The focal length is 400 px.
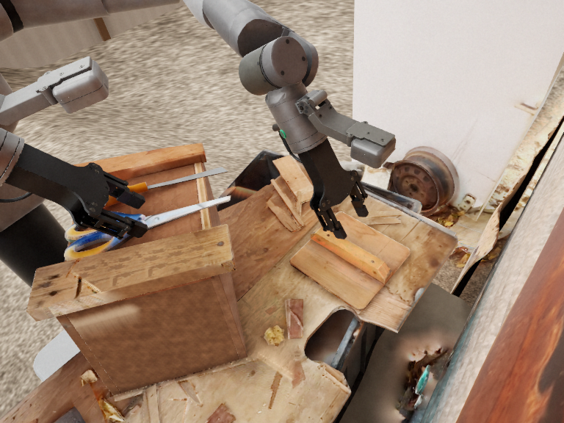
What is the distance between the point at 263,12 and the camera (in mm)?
543

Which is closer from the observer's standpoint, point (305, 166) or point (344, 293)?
point (305, 166)

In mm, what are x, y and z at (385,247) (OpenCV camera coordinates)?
(175, 62, 682)

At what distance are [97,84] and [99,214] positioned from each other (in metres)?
0.142

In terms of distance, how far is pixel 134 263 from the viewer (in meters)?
0.442

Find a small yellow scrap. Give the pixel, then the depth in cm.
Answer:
[270, 337], 60.6 cm

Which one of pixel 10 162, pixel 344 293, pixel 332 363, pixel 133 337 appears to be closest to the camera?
pixel 10 162

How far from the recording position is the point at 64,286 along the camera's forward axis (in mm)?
428

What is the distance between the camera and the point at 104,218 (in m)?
0.437

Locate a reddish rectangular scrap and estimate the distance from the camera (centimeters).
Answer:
(293, 330), 61.2 centimeters

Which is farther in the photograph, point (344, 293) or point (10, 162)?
point (344, 293)

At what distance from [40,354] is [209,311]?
1.144m

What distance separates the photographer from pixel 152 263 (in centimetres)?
43.9

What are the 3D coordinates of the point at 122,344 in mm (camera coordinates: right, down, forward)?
(-198, 165, 496)

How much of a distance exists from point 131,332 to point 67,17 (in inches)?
21.06

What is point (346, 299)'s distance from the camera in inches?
24.67

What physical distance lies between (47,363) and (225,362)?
3.335 ft

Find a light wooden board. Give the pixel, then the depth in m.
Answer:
[346,264], 0.670 m

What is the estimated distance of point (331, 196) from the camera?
58.1 centimetres

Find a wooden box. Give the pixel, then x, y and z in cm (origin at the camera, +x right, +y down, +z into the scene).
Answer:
[152,301], at (-14.7, 10.2, 45.4)

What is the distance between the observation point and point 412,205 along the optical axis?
30.74 inches
